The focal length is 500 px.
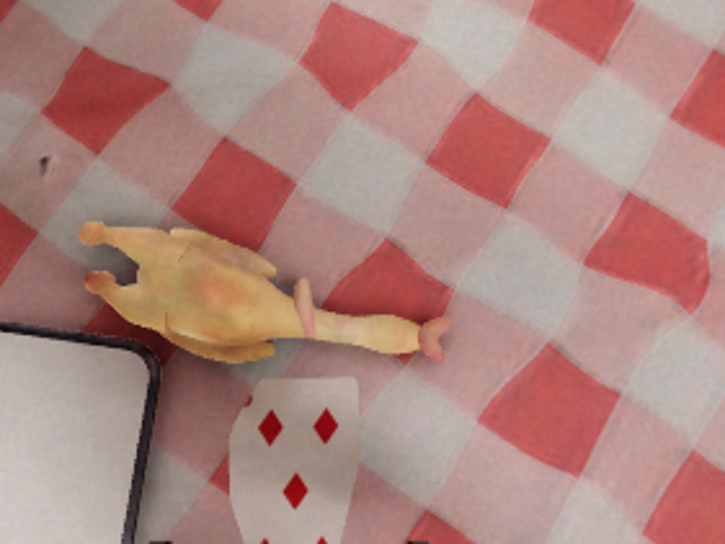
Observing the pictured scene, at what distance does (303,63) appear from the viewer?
0.727 ft

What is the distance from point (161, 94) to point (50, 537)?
0.191m

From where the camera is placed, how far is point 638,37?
0.805 ft

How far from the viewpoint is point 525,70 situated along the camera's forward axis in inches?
9.32

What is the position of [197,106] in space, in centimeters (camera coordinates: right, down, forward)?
(-7.7, -7.6, 21.3)

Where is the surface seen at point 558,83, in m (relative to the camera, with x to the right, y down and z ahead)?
(0.088, -0.089, 0.239)

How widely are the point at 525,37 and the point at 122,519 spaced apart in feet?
0.899

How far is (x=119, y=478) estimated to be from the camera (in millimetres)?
199

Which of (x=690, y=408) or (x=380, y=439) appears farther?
(x=690, y=408)

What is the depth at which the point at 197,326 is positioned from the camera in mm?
179

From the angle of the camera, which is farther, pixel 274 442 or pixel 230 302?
pixel 274 442

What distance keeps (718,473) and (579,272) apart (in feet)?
0.319

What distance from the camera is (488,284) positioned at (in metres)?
0.230

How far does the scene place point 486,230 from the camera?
0.756 ft

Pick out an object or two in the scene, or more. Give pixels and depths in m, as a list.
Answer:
- rectangular card [318, 426]: 0.214 m
- yellow rubber chicken [174, 290]: 0.176 m

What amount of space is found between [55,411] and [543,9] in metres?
0.282

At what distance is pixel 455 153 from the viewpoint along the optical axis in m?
0.230

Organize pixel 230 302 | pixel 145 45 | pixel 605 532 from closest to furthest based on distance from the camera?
pixel 230 302
pixel 145 45
pixel 605 532
